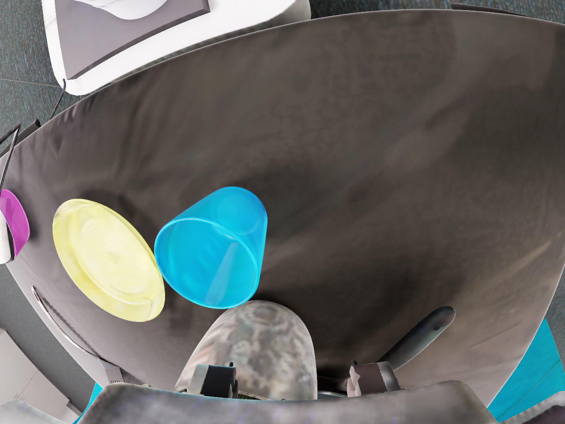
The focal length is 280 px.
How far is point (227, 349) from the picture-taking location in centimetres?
21.0

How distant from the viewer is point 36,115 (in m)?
0.844

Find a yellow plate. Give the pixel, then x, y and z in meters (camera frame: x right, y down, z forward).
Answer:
(103, 277), at (-0.245, 0.090, 0.327)

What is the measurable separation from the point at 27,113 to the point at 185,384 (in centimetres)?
138.6

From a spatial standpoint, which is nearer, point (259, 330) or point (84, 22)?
point (259, 330)

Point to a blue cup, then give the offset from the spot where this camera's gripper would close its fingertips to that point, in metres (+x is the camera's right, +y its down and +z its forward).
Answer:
(214,270), offset (-0.061, -0.017, 0.128)

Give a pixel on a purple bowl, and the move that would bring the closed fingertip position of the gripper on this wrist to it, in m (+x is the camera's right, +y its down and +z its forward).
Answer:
(18,217), offset (-0.399, -0.058, 0.194)

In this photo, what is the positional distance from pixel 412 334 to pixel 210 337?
19.3 cm

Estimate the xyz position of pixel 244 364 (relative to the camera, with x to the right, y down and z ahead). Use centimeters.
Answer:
(-3.0, 11.8, 19.5)

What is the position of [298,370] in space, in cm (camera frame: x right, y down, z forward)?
(1.3, 13.2, 21.0)

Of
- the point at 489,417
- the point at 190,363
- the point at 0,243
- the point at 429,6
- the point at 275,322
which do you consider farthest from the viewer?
the point at 429,6

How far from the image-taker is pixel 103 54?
0.311 meters

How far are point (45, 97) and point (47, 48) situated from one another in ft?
0.679

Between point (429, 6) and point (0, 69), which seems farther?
point (0, 69)

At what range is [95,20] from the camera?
287mm

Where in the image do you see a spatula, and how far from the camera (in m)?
(114, 374), 0.471 m

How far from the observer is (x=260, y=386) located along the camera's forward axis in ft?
0.589

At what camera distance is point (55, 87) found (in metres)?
0.780

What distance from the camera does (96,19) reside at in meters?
0.286

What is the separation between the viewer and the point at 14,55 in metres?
0.724

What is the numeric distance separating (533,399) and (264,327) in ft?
3.376
